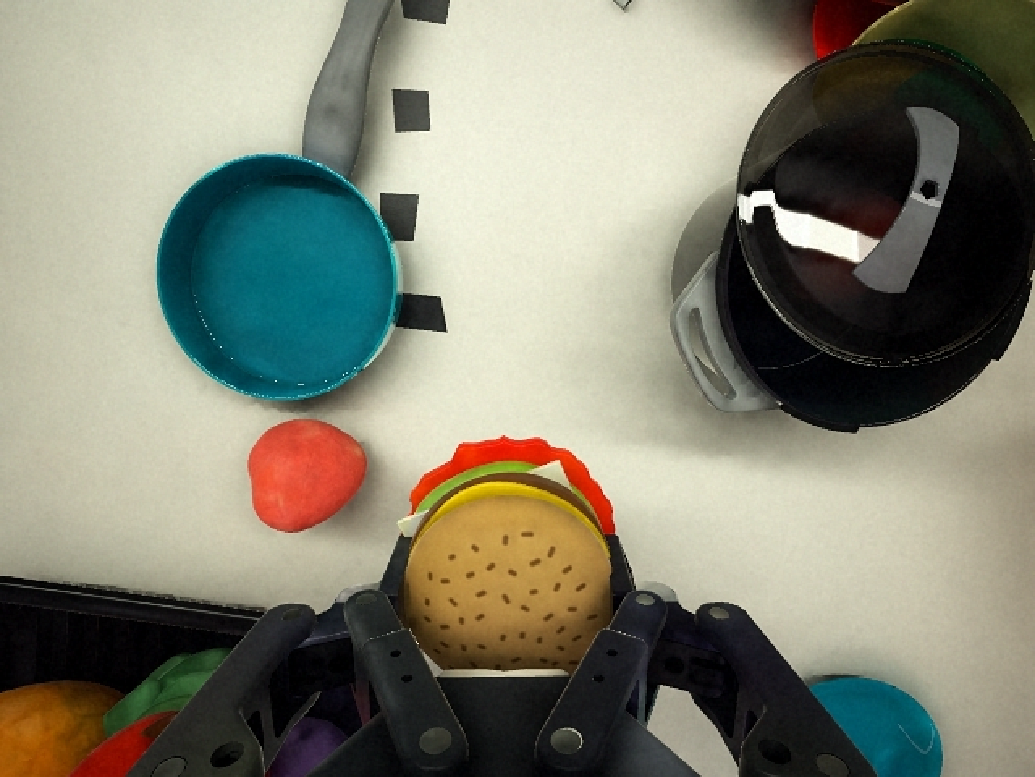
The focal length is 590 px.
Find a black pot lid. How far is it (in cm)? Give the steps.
Position in the image: (869, 224)
Opposite edges: (885, 40), (885, 367)
Span in the image = 367 − 40 = 327 px
Physical span ≈ 11.3 cm
Depth = focal length × physical span ÷ span in the image = 590 × 11.3 ÷ 327 = 20.4 cm
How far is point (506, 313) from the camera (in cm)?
30.3
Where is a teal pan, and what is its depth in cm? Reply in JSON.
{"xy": [317, 293], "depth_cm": 30.1}
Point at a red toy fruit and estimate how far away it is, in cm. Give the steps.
Position in the image: (298, 479)
Opposite edges: (249, 475), (365, 475)
Span in the image = 365 − 249 = 116 px
Physical span ≈ 5.2 cm
Depth = focal length × physical span ÷ span in the image = 590 × 5.2 ÷ 116 = 26.4 cm
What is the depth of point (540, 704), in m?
0.128
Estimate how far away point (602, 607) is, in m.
0.175
